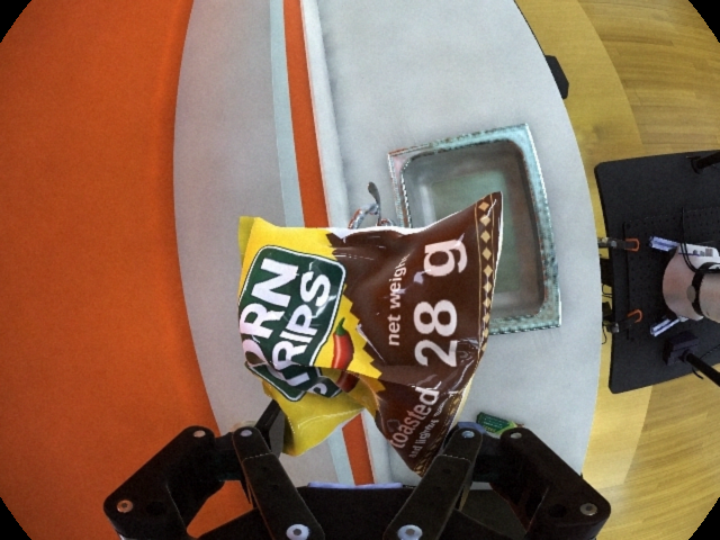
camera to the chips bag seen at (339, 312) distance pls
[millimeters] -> 110 millimeters.
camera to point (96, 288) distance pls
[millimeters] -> 216 millimeters.
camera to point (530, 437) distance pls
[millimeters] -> 85 millimeters.
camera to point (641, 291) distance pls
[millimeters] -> 471 millimeters.
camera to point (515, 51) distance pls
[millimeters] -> 529 millimeters.
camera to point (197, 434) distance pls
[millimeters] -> 88 millimeters.
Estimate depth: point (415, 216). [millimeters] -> 748 millimeters.
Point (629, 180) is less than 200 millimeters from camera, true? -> No.
